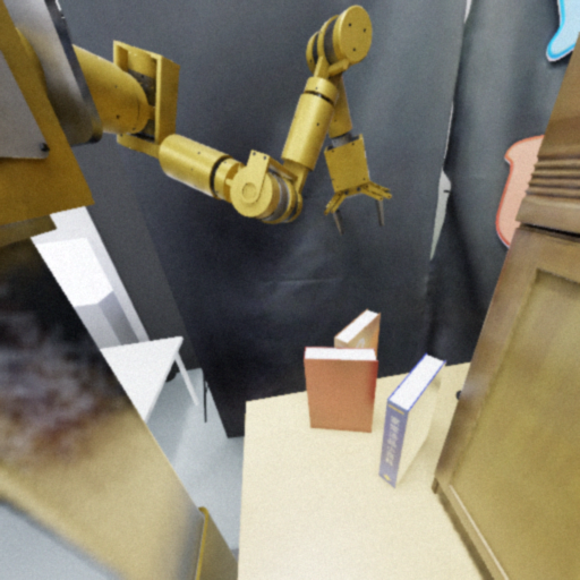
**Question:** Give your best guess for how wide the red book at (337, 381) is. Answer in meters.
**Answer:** Probably around 0.158m.

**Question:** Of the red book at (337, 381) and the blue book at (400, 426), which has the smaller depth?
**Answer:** The closer one is the blue book.

